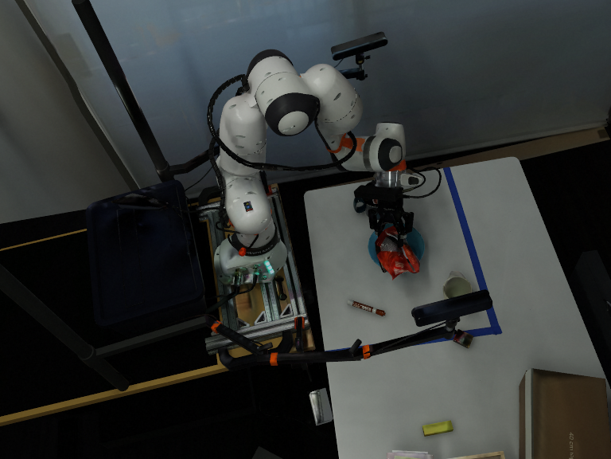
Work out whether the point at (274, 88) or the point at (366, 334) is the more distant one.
The point at (366, 334).
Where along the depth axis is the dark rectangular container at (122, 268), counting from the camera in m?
Around 1.71 m.
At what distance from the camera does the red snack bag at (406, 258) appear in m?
Around 1.73 m.
